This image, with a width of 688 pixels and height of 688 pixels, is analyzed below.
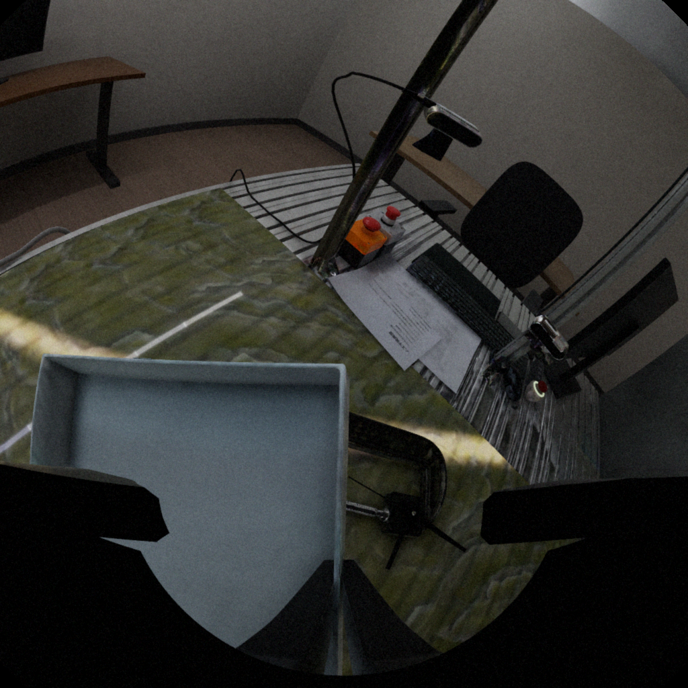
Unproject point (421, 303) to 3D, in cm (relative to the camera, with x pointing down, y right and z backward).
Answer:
(-8.7, 16.5, -67.1)

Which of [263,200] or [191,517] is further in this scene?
[263,200]

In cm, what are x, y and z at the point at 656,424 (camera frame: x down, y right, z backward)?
(22.2, 85.7, -57.1)

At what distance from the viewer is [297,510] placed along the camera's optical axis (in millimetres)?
115

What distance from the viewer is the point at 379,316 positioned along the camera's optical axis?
22.98 inches

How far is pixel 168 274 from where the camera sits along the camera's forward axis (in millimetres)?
438

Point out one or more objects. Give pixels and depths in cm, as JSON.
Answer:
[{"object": "white printed paper", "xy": [456, 334], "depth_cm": 66.3}, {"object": "computer screen", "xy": [641, 304], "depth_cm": 48.9}, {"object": "black keyboard", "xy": [449, 286], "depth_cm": 74.3}]

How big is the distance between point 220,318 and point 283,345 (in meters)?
0.100

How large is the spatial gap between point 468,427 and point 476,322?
27.8 cm

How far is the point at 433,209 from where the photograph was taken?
1.215m

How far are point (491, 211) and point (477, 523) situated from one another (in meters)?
1.398

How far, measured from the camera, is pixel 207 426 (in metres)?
0.127

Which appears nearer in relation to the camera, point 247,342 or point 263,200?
point 247,342

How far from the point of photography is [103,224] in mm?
429

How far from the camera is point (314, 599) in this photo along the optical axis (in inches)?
2.78

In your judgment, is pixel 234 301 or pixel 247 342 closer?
pixel 247 342

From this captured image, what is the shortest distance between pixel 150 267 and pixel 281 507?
45.7cm

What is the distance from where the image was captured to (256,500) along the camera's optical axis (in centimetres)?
11.7
